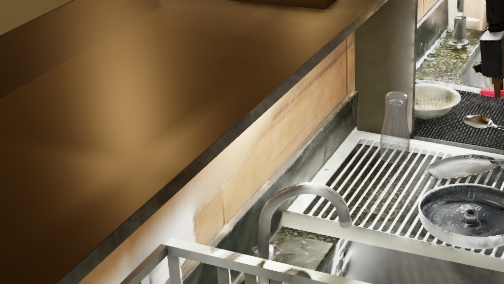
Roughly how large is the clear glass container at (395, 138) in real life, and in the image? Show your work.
Real span: about 14.7 cm
Opposite edges: (394, 91), (394, 163)
Span in pixels = 163 - 91 = 72 px
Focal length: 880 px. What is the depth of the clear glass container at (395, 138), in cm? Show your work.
Depth = focal length * real span / span in pixels = 880 * 14.7 / 72 = 179.7 cm
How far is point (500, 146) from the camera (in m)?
1.87
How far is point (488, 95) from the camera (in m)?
2.09
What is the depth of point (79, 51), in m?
1.30
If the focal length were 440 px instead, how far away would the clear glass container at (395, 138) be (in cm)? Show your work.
Depth = focal length * real span / span in pixels = 440 * 14.7 / 72 = 89.8 cm
